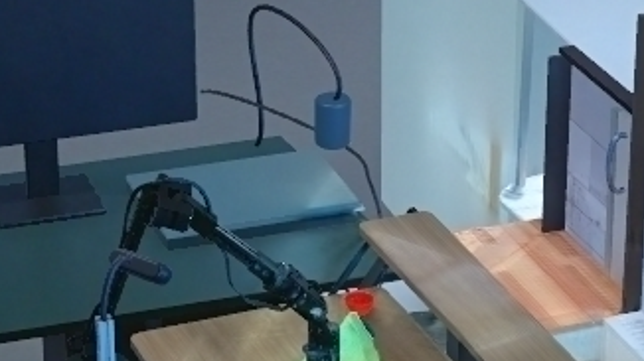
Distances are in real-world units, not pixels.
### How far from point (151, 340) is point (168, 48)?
0.74 m

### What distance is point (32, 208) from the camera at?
4.77 m

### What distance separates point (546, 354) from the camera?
3.87 m

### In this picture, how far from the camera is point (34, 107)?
4.70 m

